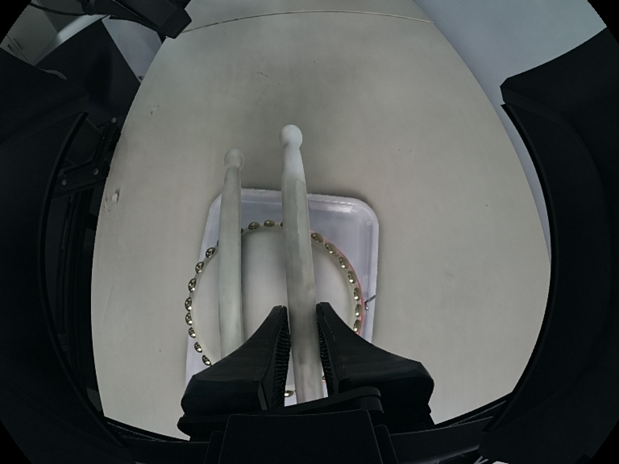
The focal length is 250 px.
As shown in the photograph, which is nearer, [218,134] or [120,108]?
[218,134]

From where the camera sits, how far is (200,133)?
0.324 m

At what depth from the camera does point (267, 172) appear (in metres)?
0.303

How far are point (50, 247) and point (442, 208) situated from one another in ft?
2.139

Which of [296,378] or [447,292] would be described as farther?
[447,292]

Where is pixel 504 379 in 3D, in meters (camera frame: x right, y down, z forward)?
(0.263, 0.200, 0.222)

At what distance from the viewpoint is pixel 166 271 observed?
10.54 inches

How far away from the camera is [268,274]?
0.156 metres

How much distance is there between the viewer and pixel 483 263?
10.56 inches

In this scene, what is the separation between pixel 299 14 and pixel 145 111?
413mm

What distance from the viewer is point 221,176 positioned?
0.991 ft

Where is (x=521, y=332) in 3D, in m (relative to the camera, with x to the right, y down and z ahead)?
(0.295, 0.140, 0.239)

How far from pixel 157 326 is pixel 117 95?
1.360 metres

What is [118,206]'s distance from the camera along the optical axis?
29.3 cm

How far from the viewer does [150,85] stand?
368 mm

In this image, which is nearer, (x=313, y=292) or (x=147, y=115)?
(x=313, y=292)

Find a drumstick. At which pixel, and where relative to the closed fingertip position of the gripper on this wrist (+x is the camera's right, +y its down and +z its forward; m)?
(296, 282), offset (-0.003, -0.022, -0.005)

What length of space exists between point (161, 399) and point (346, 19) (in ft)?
2.534
